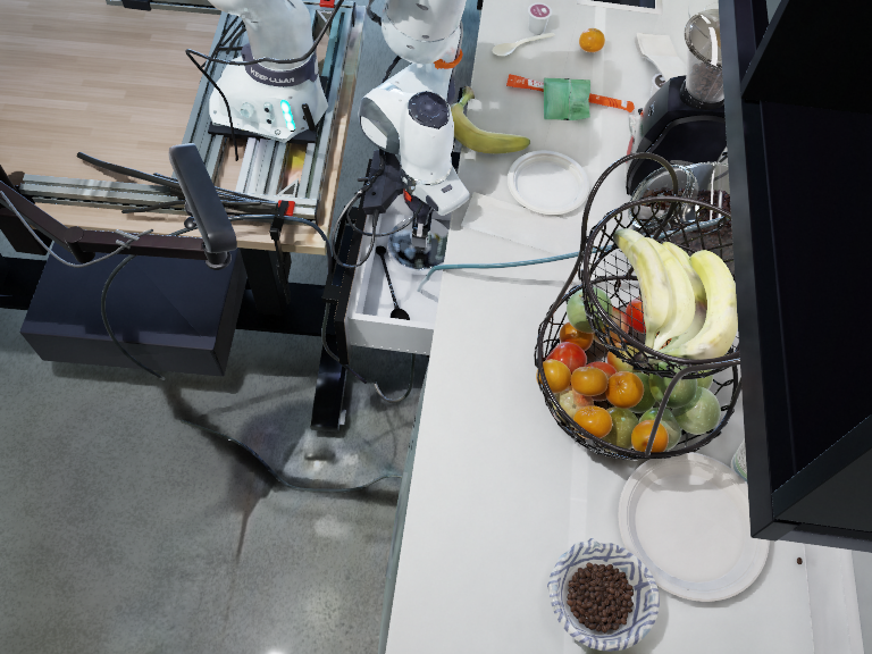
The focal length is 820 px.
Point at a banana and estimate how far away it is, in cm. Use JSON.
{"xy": [475, 139], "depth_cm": 154.2}
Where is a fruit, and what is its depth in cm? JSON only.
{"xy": [592, 376], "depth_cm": 120.6}
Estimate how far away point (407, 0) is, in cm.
109.9
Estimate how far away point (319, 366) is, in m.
2.198
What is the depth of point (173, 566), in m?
2.003
